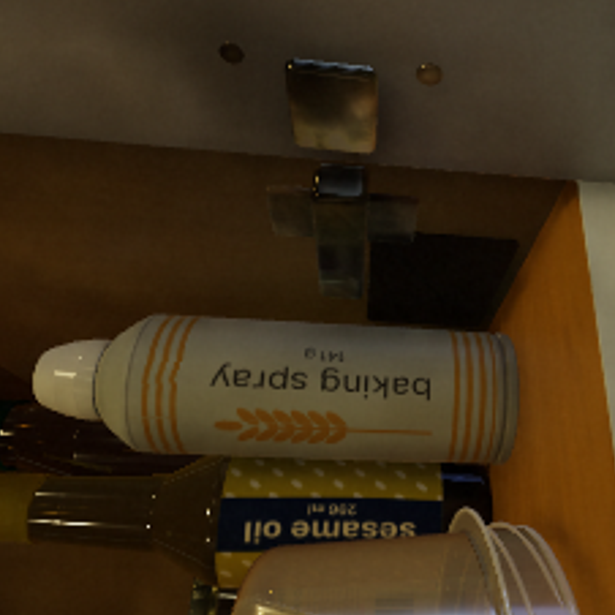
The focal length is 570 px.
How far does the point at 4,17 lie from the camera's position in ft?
0.464

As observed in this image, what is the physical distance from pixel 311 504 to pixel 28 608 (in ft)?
0.767

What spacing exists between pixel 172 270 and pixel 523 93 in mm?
170

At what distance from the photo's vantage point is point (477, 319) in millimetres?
269

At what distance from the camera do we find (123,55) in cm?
14.5

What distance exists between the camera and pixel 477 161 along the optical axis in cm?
15.5

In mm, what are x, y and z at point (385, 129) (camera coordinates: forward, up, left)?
(150, 48, -23)

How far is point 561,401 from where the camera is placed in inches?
6.48

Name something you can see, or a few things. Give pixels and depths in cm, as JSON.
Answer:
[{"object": "white spray can", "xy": [385, 404], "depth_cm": 21.8}]

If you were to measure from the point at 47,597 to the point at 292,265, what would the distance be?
0.928 ft

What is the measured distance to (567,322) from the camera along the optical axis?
0.535ft

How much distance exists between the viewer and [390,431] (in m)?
0.220

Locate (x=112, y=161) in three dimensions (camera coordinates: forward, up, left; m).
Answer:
(0.195, 0.046, 0.056)

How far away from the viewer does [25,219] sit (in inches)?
9.24
